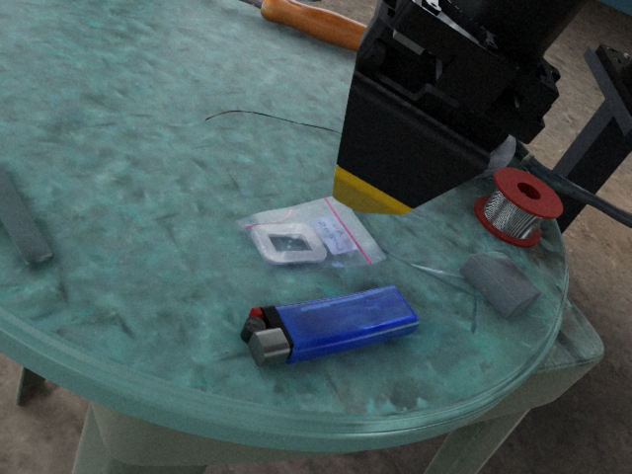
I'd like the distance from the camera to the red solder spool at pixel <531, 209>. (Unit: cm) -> 34.7
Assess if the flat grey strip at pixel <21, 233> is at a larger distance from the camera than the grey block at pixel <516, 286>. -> No
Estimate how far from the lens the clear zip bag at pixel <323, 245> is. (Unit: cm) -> 29.4
